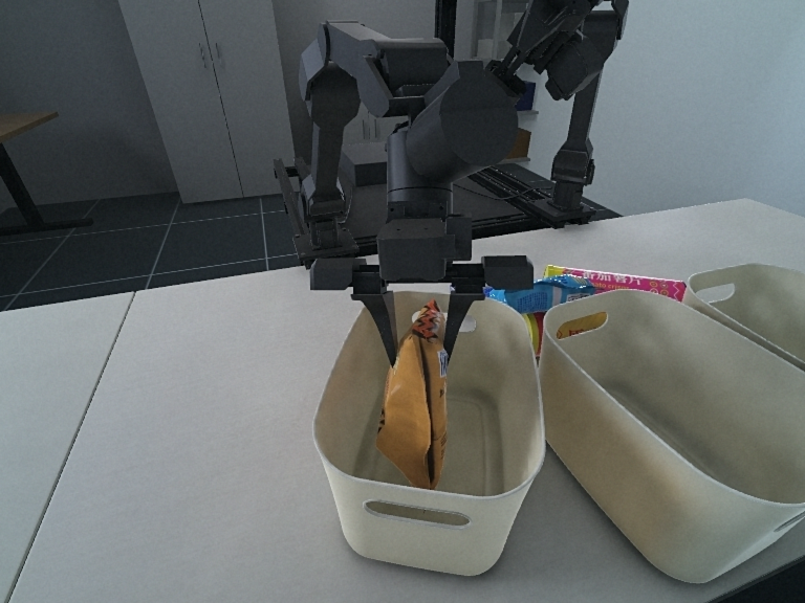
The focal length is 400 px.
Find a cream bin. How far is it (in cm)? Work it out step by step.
Pixel: (716, 425)
Opposite edges: (671, 298), (671, 576)
Size in pixels = 576 - 298 = 278 px
True size ≈ 28.0 cm
Depth = focal length * true size / size in pixels = 400 * 28.0 / 278 = 40.3 cm
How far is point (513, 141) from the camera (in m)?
0.267
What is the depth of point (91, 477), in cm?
44.2
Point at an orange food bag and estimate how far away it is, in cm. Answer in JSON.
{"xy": [409, 381], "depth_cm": 33.2}
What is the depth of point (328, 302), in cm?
72.5
